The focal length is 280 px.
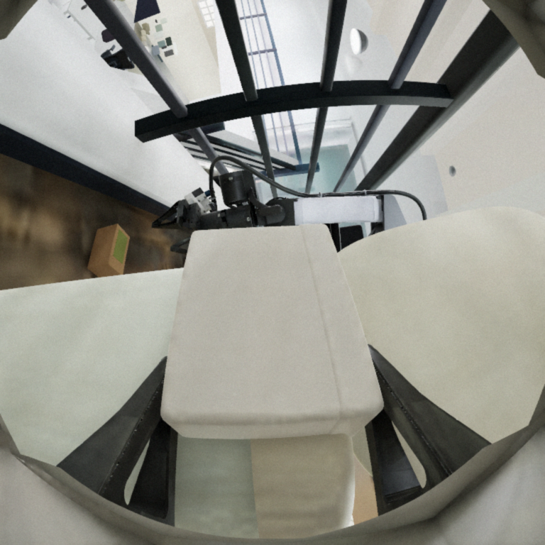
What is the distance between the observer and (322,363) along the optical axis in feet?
0.277

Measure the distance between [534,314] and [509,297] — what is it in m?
0.021

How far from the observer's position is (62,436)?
0.302ft

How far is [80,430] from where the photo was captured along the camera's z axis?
0.311 feet

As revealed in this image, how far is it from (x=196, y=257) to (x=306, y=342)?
60 mm

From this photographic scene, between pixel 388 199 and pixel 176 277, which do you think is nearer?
pixel 176 277

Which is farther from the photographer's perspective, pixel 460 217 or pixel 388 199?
pixel 388 199

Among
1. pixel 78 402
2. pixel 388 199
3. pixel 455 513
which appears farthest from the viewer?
pixel 388 199

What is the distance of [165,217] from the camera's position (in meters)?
0.546

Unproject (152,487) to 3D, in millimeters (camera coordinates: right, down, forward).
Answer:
(-43, 76, 73)

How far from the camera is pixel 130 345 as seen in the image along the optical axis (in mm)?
127

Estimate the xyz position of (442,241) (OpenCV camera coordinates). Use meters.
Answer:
(0.125, -0.023, 0.181)

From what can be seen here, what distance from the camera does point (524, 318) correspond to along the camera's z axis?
0.120 m

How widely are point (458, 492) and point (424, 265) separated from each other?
185mm

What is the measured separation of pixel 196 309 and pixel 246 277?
0.93 inches

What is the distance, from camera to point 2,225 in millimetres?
313

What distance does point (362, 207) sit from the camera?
53.9 cm
